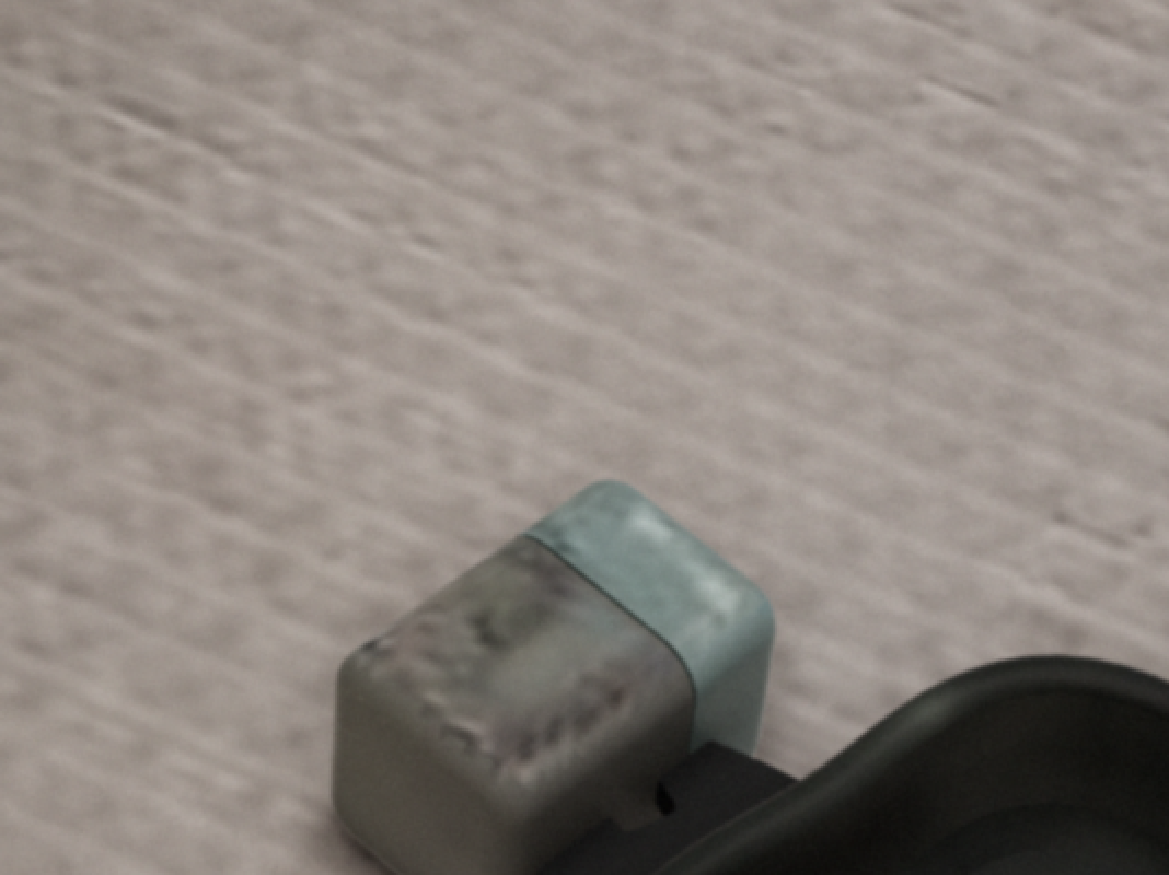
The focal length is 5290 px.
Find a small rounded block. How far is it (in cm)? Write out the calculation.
Position in the image: (732, 666)
Edge pixels: (580, 490), (763, 720)
Size in pixels = √((763 - 580)² + (720 - 490)²) = 294 px
Actual size ≈ 2.7 cm
Distance = focal length × actual size / size in pixels = 5290 × 2.7 / 294 = 48.6 cm
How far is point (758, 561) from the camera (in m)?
0.504
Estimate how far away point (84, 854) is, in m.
0.473
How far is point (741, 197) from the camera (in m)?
0.535
